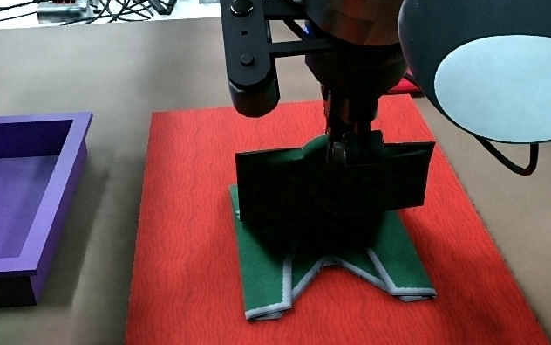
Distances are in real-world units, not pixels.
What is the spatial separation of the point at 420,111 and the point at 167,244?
54.1cm

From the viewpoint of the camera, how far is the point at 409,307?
26.20 inches

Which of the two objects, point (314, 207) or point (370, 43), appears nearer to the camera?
point (370, 43)

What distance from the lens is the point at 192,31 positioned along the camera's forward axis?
4.849 feet

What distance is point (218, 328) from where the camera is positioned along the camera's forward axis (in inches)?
25.69

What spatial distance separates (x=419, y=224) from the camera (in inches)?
30.38

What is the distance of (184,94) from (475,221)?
0.609 meters

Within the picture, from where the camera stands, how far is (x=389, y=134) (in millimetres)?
937

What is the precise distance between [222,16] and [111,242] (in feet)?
1.630

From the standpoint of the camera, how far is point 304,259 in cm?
72.2

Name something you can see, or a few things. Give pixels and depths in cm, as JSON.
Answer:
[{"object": "green sheet", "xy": [347, 213], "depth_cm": 69.1}, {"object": "hub", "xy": [58, 14], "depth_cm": 154.7}]

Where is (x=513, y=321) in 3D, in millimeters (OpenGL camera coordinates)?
(208, -131, -645)

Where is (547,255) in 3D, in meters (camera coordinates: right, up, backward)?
(0.310, -0.094, -0.837)

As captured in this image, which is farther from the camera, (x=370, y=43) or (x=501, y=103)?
(x=370, y=43)

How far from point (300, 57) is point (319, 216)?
62.5 cm

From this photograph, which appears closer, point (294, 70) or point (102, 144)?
point (102, 144)

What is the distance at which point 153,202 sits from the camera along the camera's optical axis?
82.7 centimetres

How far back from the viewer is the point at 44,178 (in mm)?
1010
